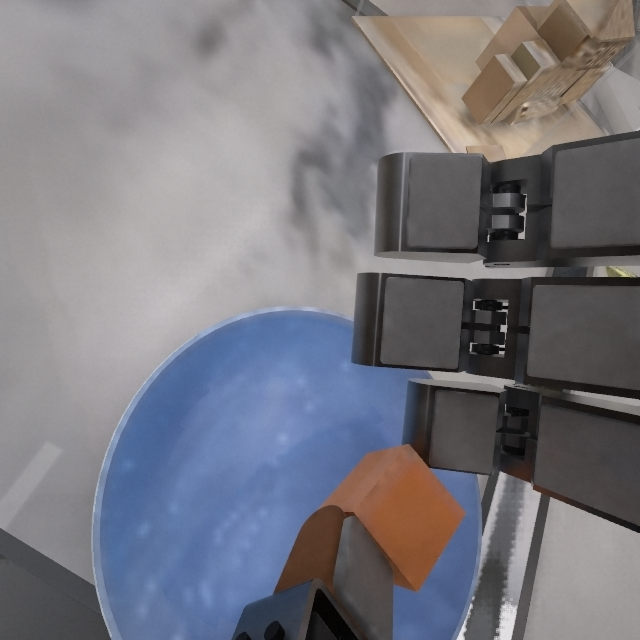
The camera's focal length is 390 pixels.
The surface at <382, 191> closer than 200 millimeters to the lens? yes
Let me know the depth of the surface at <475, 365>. 126 millimeters
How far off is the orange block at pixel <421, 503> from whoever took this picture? 121 millimeters
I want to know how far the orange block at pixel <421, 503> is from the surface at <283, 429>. 108 millimeters
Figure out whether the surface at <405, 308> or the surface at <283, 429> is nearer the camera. the surface at <405, 308>
